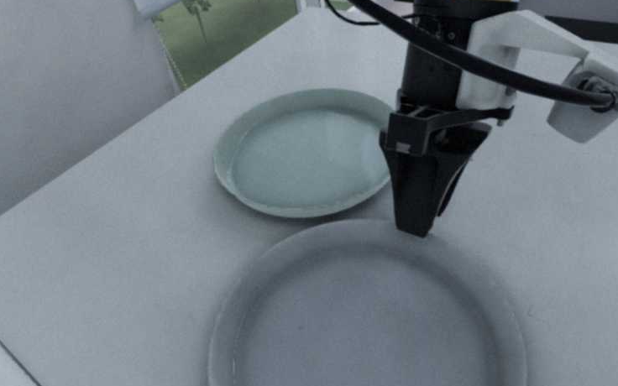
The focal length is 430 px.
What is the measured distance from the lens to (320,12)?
0.69 meters

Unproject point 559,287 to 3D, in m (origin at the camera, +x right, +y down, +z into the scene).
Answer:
(0.167, 0.063, 0.288)

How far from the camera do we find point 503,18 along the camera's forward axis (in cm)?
22.1

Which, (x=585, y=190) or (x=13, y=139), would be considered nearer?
(x=585, y=190)

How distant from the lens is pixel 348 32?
0.62m

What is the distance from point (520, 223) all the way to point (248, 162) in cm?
24.8

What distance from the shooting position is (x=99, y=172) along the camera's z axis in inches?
18.00

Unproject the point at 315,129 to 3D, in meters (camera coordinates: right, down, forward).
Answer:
(0.007, -0.066, 0.451)

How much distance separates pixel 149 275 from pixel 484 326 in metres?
0.25

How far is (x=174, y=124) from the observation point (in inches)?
19.90

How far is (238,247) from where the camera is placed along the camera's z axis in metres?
0.35

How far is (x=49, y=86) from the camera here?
1.839 ft

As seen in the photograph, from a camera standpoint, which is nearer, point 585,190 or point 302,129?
point 585,190

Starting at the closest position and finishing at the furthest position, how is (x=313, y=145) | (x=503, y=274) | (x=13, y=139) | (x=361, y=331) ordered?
(x=361, y=331) < (x=503, y=274) < (x=313, y=145) < (x=13, y=139)

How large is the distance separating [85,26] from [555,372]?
2.088ft

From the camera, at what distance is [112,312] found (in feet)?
1.06

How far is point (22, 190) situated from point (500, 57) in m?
0.60

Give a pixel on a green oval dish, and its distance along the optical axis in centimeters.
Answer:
(327,134), 44.1 centimeters
